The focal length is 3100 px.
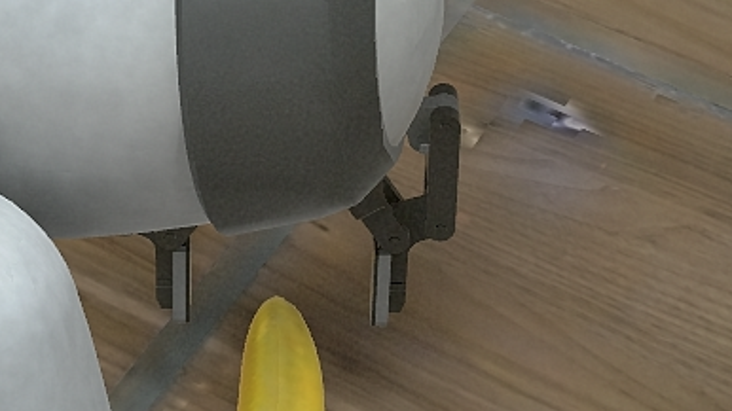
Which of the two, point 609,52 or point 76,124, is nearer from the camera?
point 76,124

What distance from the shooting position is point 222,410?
1322 millimetres

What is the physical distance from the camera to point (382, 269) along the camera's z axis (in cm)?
124.9

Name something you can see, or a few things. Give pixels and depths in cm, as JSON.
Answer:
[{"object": "yellow banana", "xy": [289, 370], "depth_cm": 129.5}]

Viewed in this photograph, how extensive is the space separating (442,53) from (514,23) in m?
0.040

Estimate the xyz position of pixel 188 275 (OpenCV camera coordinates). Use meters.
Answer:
(-0.071, 0.028, 1.248)

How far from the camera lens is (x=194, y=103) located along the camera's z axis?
62.0cm

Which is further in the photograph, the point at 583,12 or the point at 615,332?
the point at 583,12

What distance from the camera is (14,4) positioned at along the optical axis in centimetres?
61.7

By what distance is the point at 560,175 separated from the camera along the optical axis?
1414 millimetres

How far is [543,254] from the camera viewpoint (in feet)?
4.538

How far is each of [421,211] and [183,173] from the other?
1.997ft

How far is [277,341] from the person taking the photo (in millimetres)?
1306

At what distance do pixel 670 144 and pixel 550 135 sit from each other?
0.055 metres

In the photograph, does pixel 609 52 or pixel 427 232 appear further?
pixel 609 52

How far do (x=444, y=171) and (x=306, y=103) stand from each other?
0.601 m

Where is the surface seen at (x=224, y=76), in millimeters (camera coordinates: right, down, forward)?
(-28, -26, 618)

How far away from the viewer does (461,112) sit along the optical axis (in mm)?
1436
